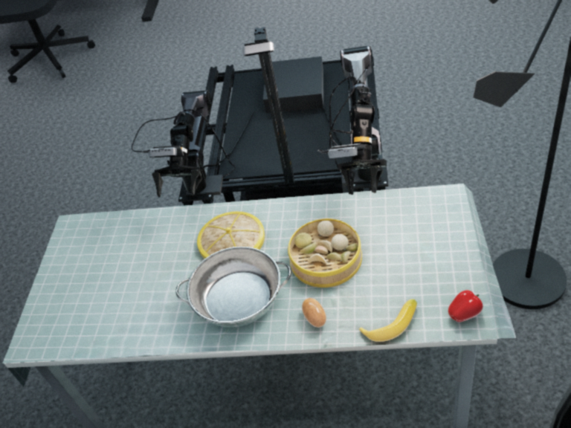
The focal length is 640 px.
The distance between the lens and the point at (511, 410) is 2.3 m.
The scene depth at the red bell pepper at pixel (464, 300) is 1.7 m.
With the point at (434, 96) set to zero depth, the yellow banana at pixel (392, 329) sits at -1.9 m.
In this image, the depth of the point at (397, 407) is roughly 2.4 m.
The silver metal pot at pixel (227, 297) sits 1.9 m from the camera.
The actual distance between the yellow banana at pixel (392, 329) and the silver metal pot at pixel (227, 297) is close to 0.5 m.
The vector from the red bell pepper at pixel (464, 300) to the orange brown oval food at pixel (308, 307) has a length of 0.4 m.
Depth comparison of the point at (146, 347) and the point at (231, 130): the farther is the point at (231, 130).
